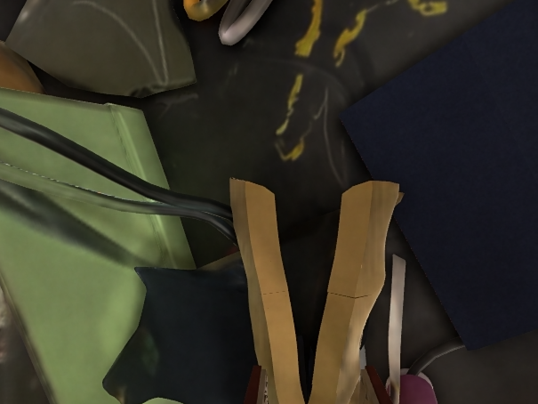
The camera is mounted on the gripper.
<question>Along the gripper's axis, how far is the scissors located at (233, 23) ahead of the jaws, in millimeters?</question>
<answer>78</answer>
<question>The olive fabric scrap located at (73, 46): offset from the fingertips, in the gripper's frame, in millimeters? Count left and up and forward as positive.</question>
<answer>[+146, +168, +98]</answer>
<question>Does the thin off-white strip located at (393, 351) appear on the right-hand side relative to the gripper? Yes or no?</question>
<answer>Yes</answer>
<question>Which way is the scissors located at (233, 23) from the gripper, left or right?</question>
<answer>left</answer>
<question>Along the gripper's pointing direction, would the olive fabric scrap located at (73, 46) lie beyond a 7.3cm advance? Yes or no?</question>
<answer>Yes</answer>
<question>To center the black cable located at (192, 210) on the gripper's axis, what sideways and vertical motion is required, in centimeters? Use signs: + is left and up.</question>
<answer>[+5.0, +7.7]</answer>
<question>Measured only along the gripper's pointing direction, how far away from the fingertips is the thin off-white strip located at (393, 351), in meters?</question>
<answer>0.028</answer>
